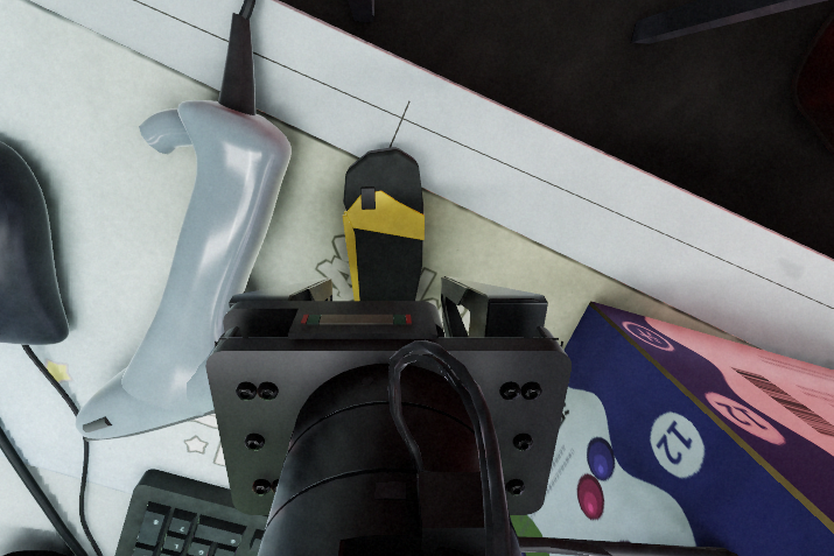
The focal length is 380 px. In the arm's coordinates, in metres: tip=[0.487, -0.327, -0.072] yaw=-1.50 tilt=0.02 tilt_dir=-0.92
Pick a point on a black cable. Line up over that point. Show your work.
Black cable: pixel (84, 483)
Going straight down, the gripper lands at: (387, 283)
Offset right in the image ≈ -0.228 m
Offset up in the image ≈ -0.170 m
Image right, in the arm's axes = (cos(yaw), sin(yaw)) = (cos(-1.50), sin(-1.50)) = (0.071, -0.997)
Image up, in the arm's axes = (-sin(yaw), cos(yaw)) = (0.997, 0.071)
Move = offset right * image right + offset up * image up = -0.228 * (0.071, -0.997) + (-0.170) * (0.997, 0.071) = (-0.186, 0.215) m
Target = tip + move = (0.487, -0.327) + (-0.186, 0.215) = (0.301, -0.112) m
Length of the move = sqrt((-0.186)^2 + 0.215^2) = 0.284 m
Already lined up (within 0.02 m)? 0.284 >= 0.02, so no
